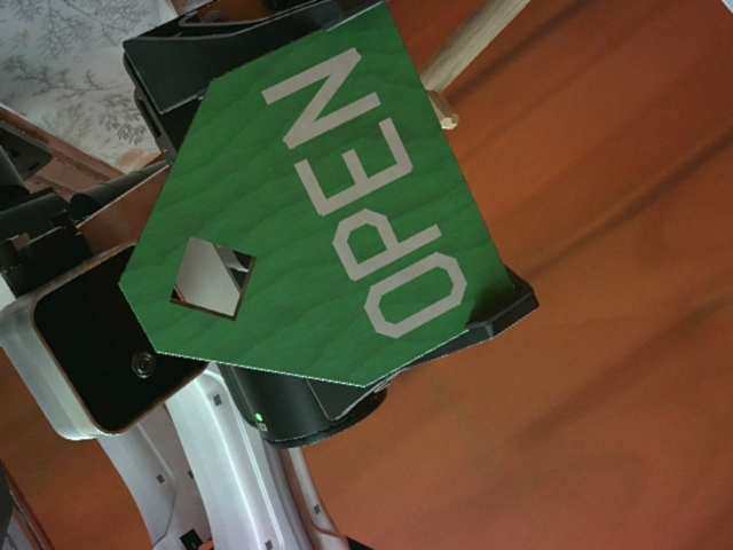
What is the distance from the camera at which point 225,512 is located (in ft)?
1.43

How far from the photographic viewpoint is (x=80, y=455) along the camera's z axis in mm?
912

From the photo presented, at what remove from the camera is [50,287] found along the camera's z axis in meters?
0.21

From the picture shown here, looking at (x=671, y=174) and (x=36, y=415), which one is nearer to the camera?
(x=671, y=174)

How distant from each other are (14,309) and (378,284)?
0.318ft

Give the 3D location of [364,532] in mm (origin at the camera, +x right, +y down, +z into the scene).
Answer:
(-2, 263, 860)

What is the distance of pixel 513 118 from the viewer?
885 millimetres

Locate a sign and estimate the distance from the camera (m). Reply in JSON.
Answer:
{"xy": [330, 203], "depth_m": 0.177}

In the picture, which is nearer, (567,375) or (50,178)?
(50,178)

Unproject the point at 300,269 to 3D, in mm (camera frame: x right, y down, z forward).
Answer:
(-14, -1, 177)

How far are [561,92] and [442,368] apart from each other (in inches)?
12.36

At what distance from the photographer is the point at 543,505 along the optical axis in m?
0.84

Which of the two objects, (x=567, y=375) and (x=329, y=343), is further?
(x=567, y=375)

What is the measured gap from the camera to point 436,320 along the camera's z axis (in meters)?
0.18

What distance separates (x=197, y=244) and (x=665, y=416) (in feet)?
2.25

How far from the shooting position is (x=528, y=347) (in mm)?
857

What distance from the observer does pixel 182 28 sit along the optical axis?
213mm

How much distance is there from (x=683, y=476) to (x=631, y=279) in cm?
19.9
